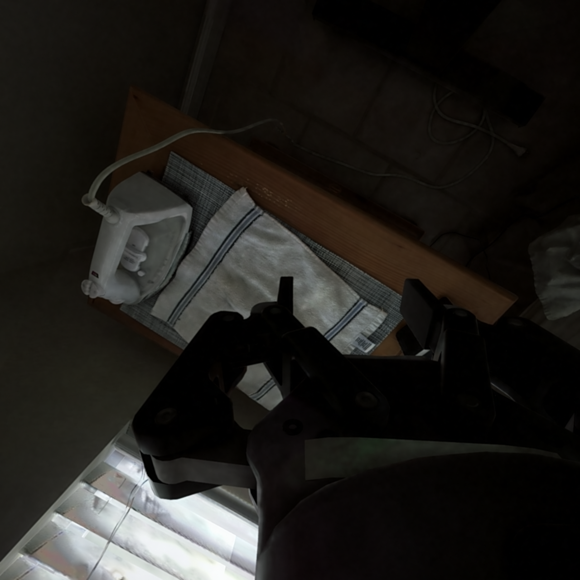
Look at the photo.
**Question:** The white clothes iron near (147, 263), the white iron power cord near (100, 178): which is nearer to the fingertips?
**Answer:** The white iron power cord.

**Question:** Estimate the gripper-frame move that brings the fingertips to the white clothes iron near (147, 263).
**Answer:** Left: 270 millimetres; down: 94 millimetres; forward: 289 millimetres.

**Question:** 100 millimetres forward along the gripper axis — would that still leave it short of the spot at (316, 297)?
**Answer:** Yes.

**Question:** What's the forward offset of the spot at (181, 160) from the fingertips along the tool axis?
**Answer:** Approx. 332 millimetres.

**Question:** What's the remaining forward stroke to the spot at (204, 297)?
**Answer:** Approx. 309 millimetres.

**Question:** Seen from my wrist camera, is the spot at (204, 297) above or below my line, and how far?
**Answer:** Down: 165 millimetres.

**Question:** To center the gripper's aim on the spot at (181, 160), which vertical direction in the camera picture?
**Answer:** Up.

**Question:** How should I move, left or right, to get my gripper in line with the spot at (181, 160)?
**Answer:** Left.

